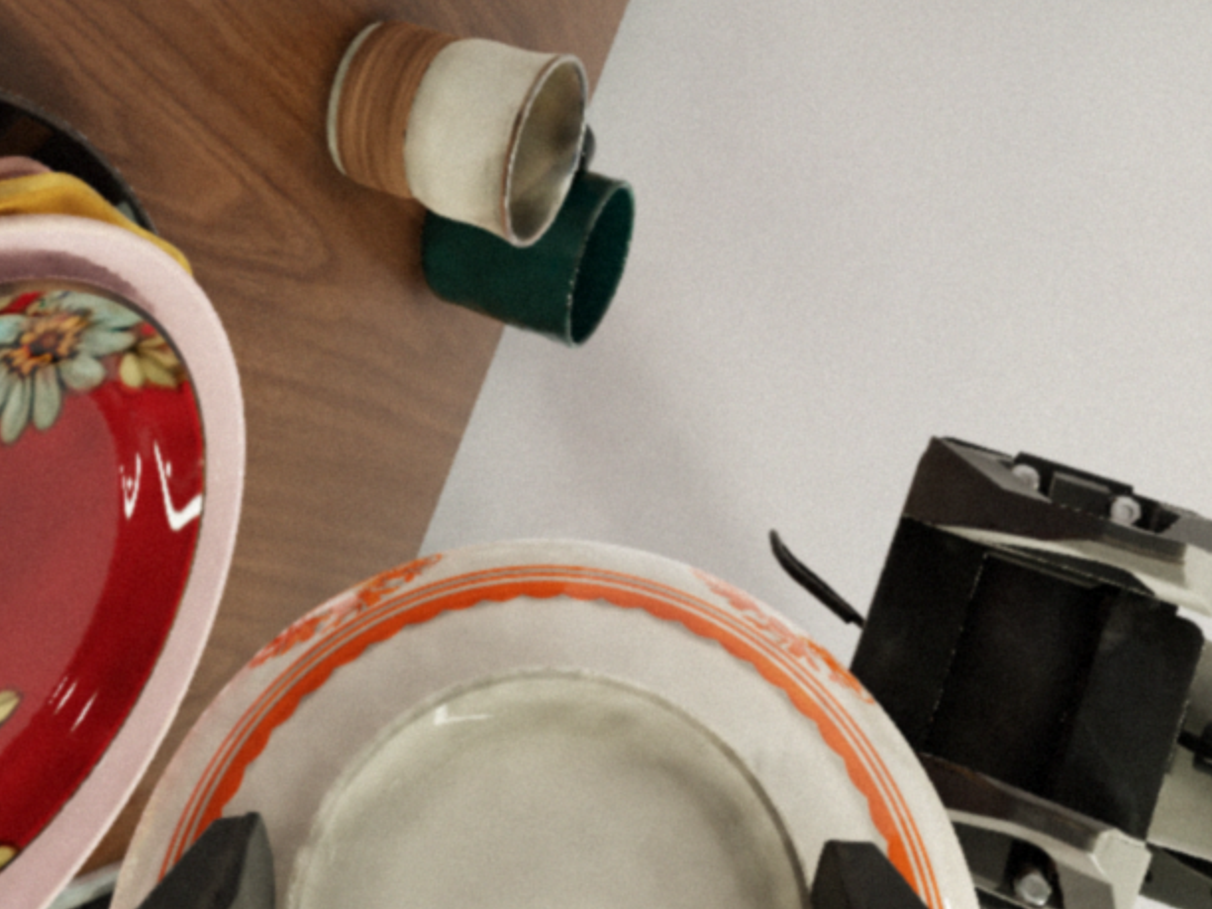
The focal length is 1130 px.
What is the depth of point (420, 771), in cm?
11.0
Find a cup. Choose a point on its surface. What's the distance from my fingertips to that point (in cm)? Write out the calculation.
Where the fingertips would meet: at (548, 883), depth ≈ 9.7 cm
Cup: at (432, 111), depth ≈ 42.7 cm
Ahead = object depth − fingertip depth = 42.7 − 9.7 = 33.0 cm
Right of the fingertips ≈ -4.1 cm
Down from the fingertips ≈ -15.3 cm
Total distance = √(ahead² + right² + down²) = √(33.0² + (-4.1)² + (-15.3)²) = 36.6 cm
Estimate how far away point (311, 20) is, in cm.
41.8
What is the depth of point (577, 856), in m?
0.107
